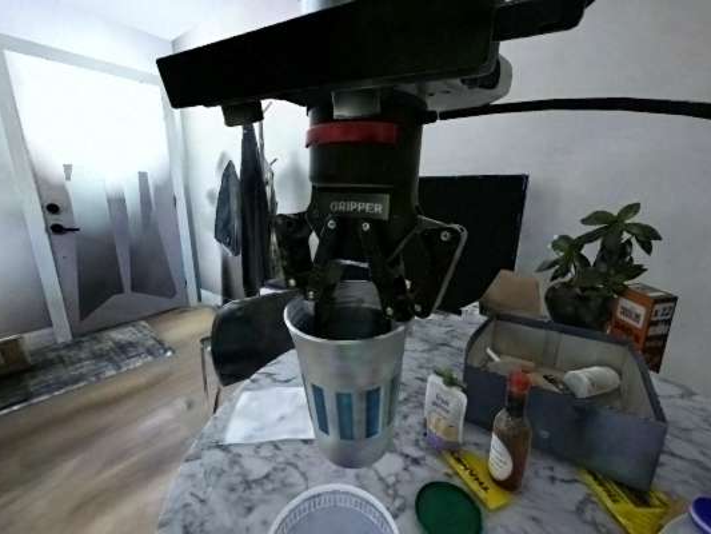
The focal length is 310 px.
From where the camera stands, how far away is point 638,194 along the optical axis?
3.662 feet

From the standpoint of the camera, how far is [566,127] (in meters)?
1.198

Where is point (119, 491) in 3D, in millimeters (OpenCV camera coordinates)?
(-948, 898, 1205)

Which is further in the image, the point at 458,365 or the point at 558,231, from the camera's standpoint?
the point at 558,231

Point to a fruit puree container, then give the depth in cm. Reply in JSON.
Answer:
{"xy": [447, 399], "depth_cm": 50.9}

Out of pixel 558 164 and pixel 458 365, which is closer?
pixel 458 365

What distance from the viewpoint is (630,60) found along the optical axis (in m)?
1.063

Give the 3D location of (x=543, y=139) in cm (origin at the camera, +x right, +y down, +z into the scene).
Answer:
(75.1, -51.2, 124.7)

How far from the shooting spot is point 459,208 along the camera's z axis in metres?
1.268

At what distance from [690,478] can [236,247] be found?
2098 mm

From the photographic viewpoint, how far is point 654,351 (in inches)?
33.01

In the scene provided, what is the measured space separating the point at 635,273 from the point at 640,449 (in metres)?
0.614

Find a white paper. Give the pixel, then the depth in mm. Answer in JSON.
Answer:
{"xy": [250, 421], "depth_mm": 572}

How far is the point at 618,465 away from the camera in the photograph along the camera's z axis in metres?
0.461

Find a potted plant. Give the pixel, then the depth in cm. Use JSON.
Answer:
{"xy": [592, 314], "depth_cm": 92.7}

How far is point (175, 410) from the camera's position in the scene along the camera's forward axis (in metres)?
1.655

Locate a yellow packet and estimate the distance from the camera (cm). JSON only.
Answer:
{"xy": [622, 502], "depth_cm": 43.4}

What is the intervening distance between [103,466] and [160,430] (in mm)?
242

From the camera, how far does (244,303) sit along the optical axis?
3.491 feet

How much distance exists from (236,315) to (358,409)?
0.957 m

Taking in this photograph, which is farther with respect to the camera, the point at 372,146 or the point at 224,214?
the point at 224,214
